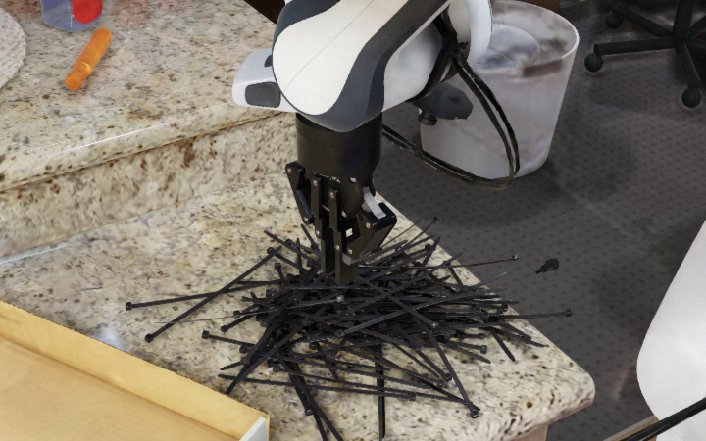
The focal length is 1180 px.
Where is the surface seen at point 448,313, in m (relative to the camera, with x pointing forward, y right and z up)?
(1.204, 0.097, -0.094)

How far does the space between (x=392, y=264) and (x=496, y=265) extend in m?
1.465

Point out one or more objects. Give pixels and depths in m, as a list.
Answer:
- black zip ties (317,311): 1.190 m

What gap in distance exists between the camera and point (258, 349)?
45.40 inches

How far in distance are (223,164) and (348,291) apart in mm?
260

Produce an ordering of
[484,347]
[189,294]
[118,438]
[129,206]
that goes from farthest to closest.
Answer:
[129,206], [189,294], [484,347], [118,438]

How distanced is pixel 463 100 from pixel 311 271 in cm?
30.5

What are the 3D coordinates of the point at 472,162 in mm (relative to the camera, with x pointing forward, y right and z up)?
(2981, 300, 147)

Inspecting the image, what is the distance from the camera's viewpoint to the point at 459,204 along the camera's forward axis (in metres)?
2.915

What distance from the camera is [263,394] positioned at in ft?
3.626

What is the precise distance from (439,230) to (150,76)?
1.532 m

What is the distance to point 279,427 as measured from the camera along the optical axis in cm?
107.0

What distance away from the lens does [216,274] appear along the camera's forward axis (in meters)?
1.253

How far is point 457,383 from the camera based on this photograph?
3.631ft

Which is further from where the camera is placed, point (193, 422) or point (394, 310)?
point (394, 310)

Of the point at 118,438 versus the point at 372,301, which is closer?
the point at 118,438

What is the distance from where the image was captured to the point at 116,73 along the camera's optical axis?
1.366 meters

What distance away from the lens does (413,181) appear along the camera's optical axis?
9.816 feet
